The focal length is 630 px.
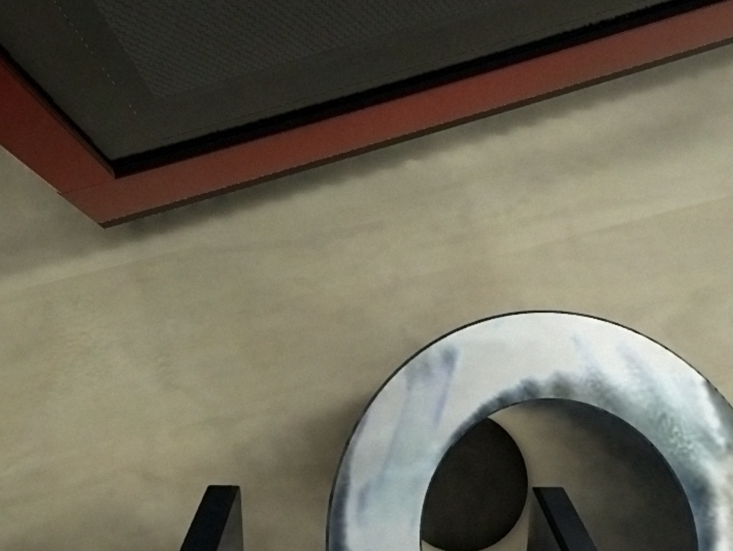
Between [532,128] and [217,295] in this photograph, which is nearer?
[217,295]

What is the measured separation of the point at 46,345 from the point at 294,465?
132 millimetres

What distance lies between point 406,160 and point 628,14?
119 millimetres

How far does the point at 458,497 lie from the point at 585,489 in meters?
0.09

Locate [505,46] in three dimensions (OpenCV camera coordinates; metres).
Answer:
(0.056, -0.092, 0.254)

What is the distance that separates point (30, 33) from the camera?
17.1 centimetres

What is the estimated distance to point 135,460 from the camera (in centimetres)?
29.2

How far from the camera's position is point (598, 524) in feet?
0.66

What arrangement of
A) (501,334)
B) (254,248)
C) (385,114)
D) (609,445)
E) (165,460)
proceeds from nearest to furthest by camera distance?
(501,334)
(609,445)
(385,114)
(165,460)
(254,248)

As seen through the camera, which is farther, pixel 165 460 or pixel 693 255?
pixel 693 255

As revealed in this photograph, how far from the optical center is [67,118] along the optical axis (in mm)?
211

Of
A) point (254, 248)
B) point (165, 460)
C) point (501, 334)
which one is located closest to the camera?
point (501, 334)

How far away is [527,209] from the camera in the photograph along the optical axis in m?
0.32

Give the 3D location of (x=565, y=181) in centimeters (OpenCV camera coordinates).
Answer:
(10.2, -4.8, 32.3)

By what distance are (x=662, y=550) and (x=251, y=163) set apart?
20.4 cm

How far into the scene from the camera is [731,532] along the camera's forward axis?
0.14m

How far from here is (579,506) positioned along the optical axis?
0.723 feet

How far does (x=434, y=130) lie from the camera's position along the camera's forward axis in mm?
297

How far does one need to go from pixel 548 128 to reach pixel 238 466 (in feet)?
0.75

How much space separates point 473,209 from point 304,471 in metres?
0.15

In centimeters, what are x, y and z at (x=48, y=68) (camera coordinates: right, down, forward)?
(-9.4, -6.1, 18.6)

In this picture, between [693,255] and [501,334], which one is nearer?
[501,334]

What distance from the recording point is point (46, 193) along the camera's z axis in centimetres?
32.0
